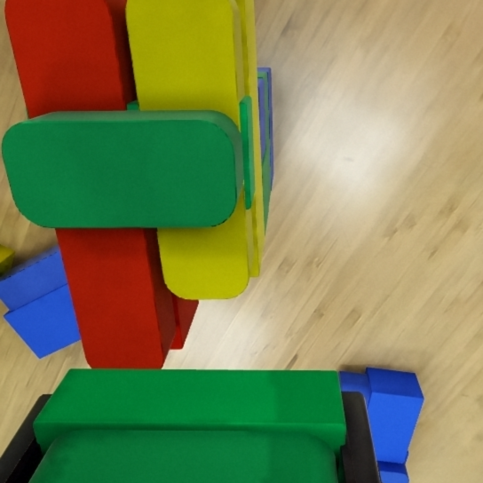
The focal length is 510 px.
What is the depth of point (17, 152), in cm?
12.9
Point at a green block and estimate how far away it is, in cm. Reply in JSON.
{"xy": [191, 167], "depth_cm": 13.0}
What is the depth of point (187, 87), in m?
0.139
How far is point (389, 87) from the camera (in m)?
0.299
